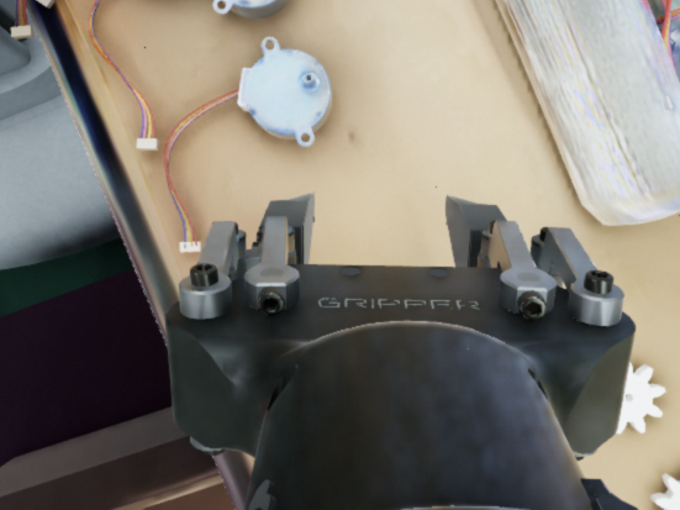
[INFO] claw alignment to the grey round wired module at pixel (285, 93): 0.039m left, 0.033m up
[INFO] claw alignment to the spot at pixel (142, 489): 0.141m left, 0.216m down
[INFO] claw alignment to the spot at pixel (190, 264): 0.084m left, 0.043m down
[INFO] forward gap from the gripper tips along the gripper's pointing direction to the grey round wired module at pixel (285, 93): 0.047m
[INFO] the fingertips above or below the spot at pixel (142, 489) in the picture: above
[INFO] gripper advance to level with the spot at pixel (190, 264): 0.038m
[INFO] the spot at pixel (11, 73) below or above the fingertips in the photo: above
